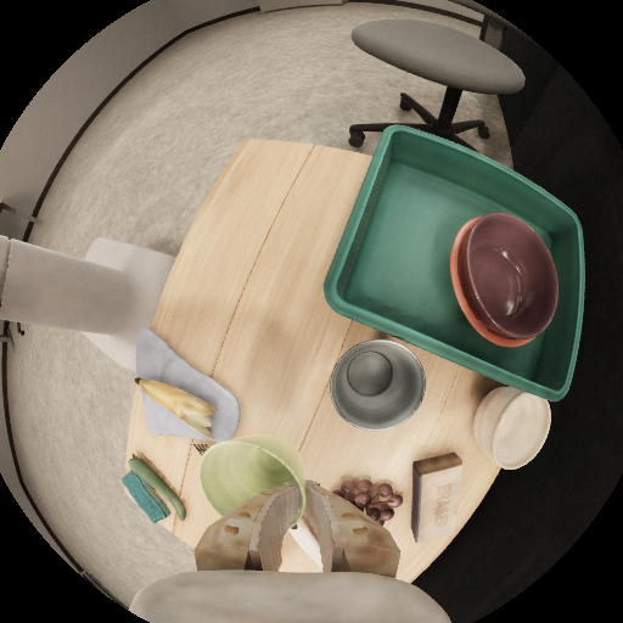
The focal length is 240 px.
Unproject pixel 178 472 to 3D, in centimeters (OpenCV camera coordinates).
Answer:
(-22.5, 27.2, 30.1)

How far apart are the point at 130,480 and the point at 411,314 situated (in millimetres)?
573

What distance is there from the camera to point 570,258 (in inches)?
7.80

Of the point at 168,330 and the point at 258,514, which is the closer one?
the point at 258,514

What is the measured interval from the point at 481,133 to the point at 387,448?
4.241 feet

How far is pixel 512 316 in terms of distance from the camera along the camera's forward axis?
0.233 metres

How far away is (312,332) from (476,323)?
0.194 m

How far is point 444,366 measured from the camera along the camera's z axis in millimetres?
265

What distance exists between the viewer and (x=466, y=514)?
0.220 metres

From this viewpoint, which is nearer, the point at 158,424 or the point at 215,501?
the point at 215,501

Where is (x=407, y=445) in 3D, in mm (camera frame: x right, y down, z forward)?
(121, 171, 258)

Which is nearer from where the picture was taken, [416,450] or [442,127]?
[416,450]

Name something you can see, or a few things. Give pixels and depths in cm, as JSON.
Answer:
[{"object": "dark purple bowl", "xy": [501, 291], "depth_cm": 24.6}, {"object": "grey cup", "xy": [375, 371], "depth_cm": 27.6}, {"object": "dark purple grapes", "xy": [364, 497], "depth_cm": 22.8}, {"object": "off-white cup", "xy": [511, 442], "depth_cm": 21.5}, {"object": "half peeled banana", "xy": [175, 397], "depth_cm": 27.8}, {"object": "green chili pepper", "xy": [140, 462], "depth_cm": 29.5}]

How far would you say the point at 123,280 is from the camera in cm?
47.6

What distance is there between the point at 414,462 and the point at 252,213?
417 mm

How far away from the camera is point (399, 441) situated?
0.261 metres

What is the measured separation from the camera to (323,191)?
1.064 feet

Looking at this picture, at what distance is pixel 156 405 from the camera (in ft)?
1.028
